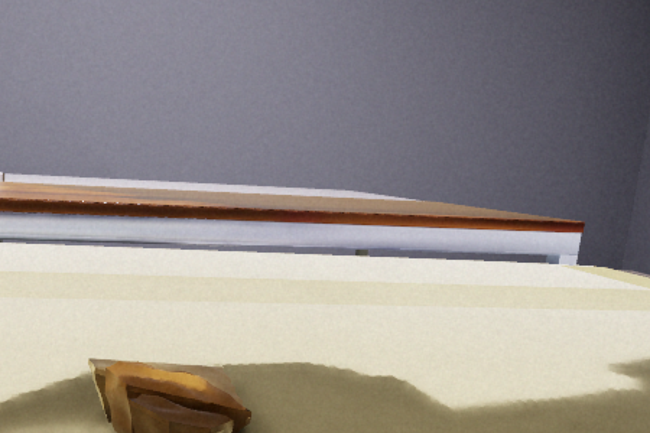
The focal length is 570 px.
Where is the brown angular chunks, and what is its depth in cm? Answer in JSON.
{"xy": [195, 414], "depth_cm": 8.8}
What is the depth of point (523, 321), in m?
0.199
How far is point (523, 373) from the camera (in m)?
0.143
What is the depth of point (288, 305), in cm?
20.0
